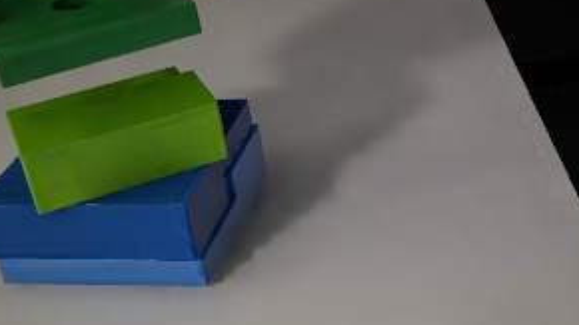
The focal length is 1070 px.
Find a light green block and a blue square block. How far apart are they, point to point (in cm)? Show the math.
Light green block: at (100, 146), depth ≈ 31.8 cm
Blue square block: at (108, 228), depth ≈ 32.5 cm
Gap in the image plane ≈ 2.5 cm
Depth gap = 32.5 - 31.8 = 0.7 cm
Total distance = sqrt(gap in the image plane^2 + depth gap^2) = sqrt(2.5^2 + 0.7^2) = 2.6 cm
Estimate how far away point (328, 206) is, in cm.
36.6
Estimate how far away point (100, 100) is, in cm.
36.3
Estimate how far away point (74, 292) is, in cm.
33.6
